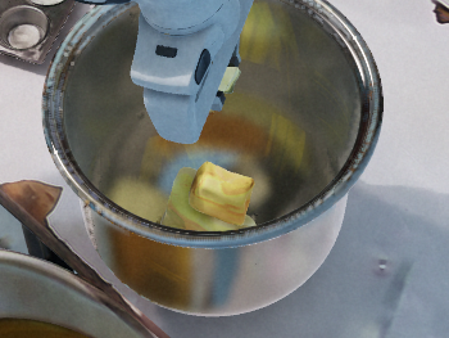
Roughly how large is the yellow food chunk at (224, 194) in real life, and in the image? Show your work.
Actual size: about 7.0 cm
Endpoints: (192, 182), (248, 204)
Size in the image = sqrt((248 - 192)^2 + (204 - 182)^2) = 60 px
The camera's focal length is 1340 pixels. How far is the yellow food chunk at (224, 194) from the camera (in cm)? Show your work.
Distance = focal length * actual size / size in the image = 1340 * 7.0 / 60 = 156.3 cm
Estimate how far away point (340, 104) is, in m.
1.485
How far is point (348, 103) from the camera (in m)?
1.455
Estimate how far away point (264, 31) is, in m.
1.516
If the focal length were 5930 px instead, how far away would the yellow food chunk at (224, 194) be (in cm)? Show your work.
Distance = focal length * actual size / size in the image = 5930 * 7.0 / 60 = 691.8 cm
